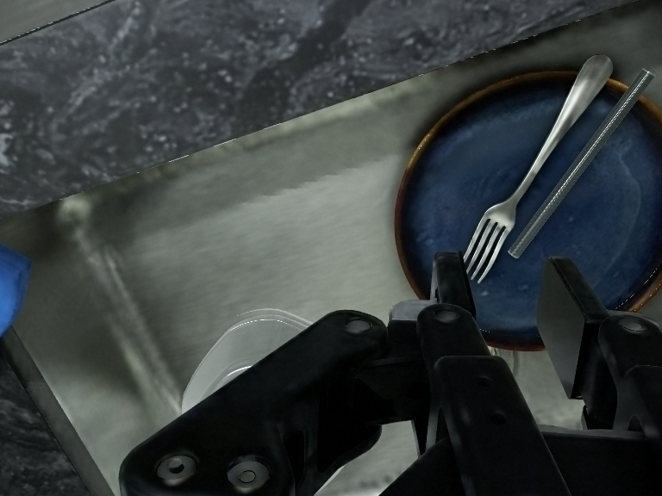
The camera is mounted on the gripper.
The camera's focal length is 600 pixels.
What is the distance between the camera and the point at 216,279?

It's 511 mm away.

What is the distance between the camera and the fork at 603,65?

It's 402 mm away.

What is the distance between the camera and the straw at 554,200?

It's 440 mm away.

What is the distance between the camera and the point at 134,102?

It's 328 mm away.

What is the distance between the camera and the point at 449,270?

It's 150 mm away.

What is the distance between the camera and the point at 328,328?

It's 117 mm away.

